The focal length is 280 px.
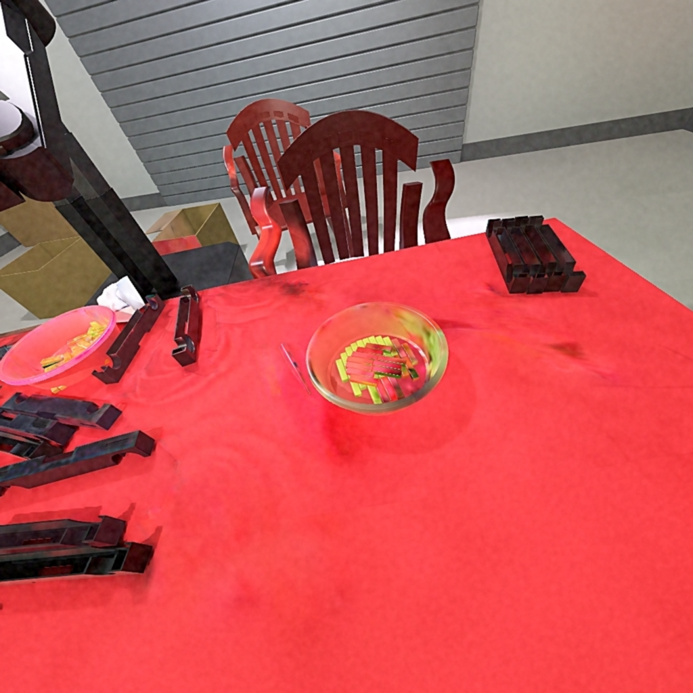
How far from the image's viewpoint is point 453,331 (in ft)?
1.34

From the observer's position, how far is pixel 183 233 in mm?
1580

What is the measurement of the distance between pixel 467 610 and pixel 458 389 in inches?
7.94

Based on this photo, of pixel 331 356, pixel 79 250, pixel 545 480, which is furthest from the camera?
pixel 79 250

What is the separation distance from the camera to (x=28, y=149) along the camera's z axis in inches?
16.83

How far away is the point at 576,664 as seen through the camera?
0.19m

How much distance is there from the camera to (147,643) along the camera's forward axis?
234mm

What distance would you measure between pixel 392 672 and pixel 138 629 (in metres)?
0.21

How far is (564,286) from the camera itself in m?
0.42

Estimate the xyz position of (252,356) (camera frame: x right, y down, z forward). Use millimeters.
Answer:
(-147, 15, 439)

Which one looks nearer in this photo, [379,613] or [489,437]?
[379,613]

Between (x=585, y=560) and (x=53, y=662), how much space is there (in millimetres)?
444

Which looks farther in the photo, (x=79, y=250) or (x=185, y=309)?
(x=79, y=250)

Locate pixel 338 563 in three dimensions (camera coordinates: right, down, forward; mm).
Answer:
(-7, 191, 249)

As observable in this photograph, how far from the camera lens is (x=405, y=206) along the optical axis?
0.74m

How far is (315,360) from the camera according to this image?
363mm

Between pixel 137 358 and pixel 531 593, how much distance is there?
58.7 centimetres
